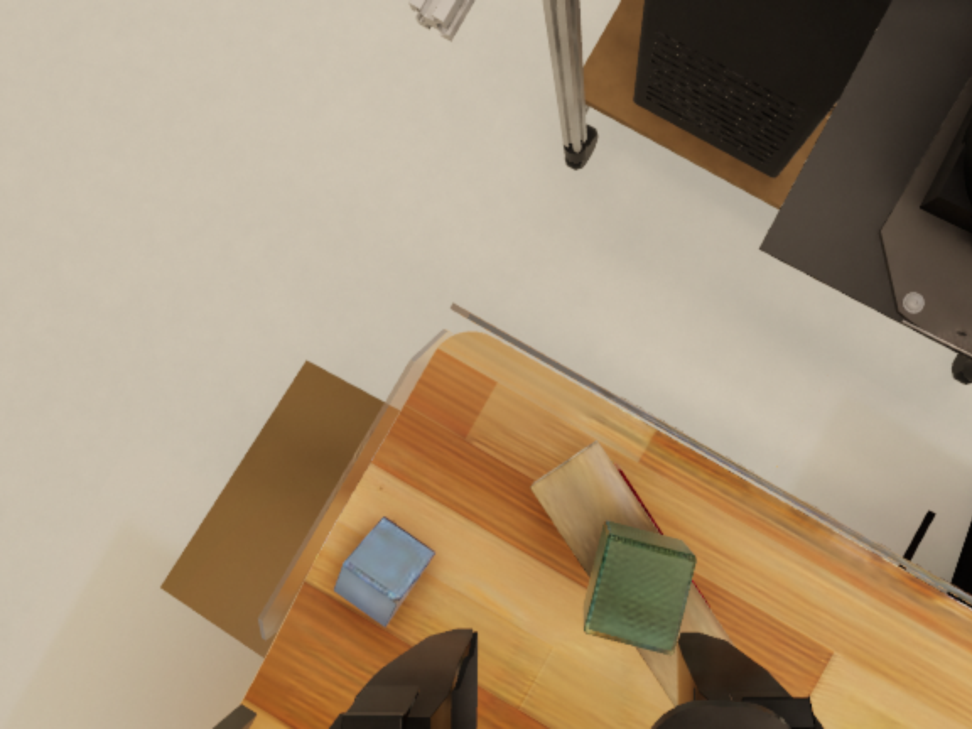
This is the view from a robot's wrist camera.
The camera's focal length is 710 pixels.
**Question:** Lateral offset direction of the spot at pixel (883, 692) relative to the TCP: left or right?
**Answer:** Right

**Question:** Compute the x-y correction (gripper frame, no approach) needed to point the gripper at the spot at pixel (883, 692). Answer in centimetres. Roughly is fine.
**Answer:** Right 13 centimetres, down 7 centimetres

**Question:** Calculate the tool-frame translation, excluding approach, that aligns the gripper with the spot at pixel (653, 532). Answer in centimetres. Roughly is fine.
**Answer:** Right 3 centimetres, up 2 centimetres

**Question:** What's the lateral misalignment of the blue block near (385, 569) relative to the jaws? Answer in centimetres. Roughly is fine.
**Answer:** Left 8 centimetres

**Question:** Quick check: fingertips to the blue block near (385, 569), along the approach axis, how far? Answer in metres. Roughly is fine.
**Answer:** 0.14 metres

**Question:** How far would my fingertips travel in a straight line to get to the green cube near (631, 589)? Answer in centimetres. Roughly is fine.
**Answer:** 5 centimetres

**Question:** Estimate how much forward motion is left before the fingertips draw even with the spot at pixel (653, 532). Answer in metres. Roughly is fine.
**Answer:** 0.07 metres

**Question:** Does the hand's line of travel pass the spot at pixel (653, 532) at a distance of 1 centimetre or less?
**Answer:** No

